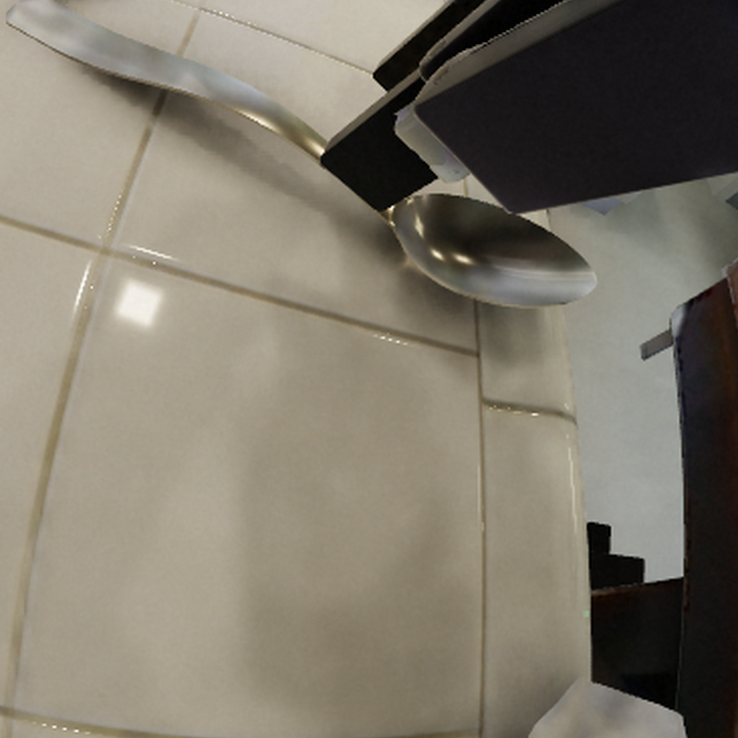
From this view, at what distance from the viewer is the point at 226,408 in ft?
0.45

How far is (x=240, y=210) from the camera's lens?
15.9 cm

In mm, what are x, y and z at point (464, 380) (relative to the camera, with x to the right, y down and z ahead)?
(28, 4, 174)

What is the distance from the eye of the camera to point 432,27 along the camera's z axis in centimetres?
13.4

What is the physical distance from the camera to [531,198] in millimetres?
88

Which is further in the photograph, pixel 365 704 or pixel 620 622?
pixel 620 622

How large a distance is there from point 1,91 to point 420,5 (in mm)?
204

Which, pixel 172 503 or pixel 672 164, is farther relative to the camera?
pixel 172 503

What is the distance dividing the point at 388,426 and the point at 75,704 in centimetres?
10.3

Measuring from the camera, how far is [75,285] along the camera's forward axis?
0.13m

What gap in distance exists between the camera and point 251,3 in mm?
194

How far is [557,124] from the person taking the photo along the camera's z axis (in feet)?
0.23

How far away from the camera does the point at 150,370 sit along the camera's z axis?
0.13 metres

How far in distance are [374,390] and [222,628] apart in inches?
2.87

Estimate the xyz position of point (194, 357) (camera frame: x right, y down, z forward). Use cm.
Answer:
(-4.2, -0.2, 13.8)

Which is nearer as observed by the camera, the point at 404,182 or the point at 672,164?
the point at 672,164

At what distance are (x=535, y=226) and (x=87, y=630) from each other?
6.76 inches
